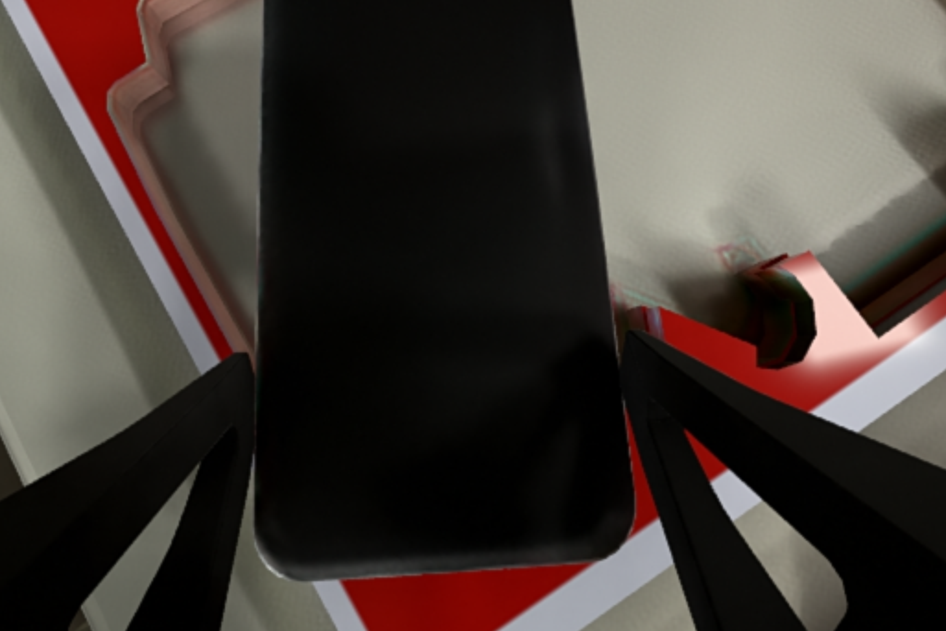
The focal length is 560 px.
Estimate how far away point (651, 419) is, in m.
0.107
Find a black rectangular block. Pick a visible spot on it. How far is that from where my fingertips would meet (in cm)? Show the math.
Where the fingertips would meet: pixel (439, 364), depth ≈ 11.9 cm
Black rectangular block: pixel (467, 456), depth ≈ 11.7 cm
Ahead = object depth − fingertip depth = 11.7 − 11.9 = -0.2 cm
Right of the fingertips ≈ 0.6 cm
Down from the fingertips ≈ 1.9 cm
Total distance = √(ahead² + right² + down²) = √((-0.2)² + 0.6² + 1.9²) = 2.0 cm
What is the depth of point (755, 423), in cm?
7.4
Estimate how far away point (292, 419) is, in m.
0.116
